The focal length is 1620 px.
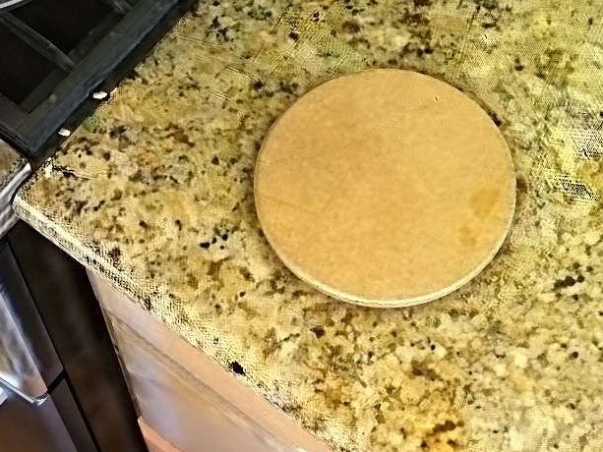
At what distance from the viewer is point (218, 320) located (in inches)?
42.74

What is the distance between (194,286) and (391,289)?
133 millimetres

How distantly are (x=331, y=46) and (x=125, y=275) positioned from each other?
0.226 m

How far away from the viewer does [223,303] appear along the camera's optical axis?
109.1 cm

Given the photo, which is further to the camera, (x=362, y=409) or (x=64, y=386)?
(x=64, y=386)

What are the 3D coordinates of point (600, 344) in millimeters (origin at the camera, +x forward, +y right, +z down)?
(1076, 200, 79)

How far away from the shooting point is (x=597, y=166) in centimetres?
113.0

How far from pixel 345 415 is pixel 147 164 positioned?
0.749 ft

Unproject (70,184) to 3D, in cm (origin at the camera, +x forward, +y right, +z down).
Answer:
(112.8, -16.0, -2.9)

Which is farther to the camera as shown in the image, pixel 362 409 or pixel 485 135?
pixel 485 135

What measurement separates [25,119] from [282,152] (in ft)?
0.584

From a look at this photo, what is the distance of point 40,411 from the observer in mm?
1439

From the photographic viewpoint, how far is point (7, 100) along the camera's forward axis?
112.7 cm

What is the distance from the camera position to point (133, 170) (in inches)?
44.58

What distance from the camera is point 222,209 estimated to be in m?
1.119

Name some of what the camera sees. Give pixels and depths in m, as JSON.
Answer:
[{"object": "light brown round board", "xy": [405, 212], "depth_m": 1.106}]

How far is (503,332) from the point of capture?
1080 millimetres

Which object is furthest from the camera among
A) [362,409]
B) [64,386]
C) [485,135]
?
[64,386]
